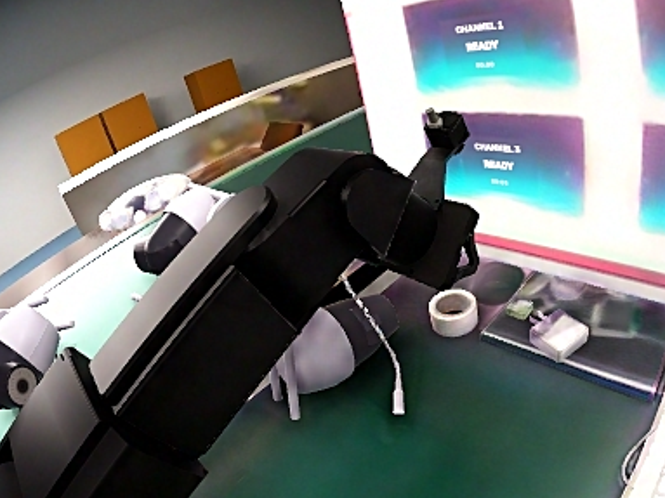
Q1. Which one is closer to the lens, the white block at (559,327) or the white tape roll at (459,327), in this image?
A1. The white block.

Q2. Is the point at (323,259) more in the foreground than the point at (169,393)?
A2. Nope.

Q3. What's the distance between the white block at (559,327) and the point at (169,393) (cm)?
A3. 36.4 centimetres.

